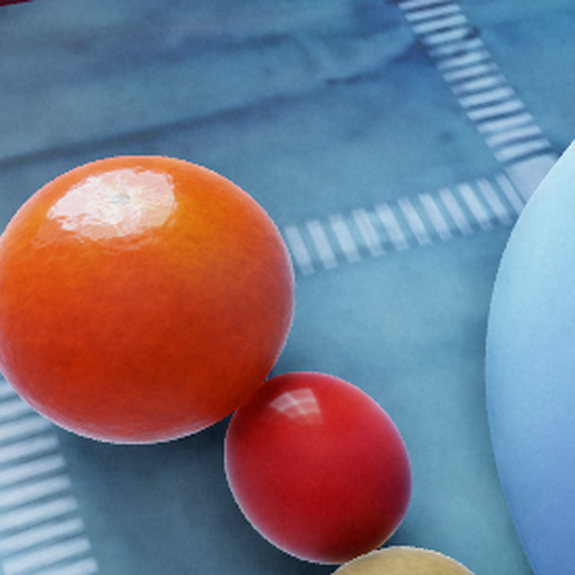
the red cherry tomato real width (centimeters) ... 2.7
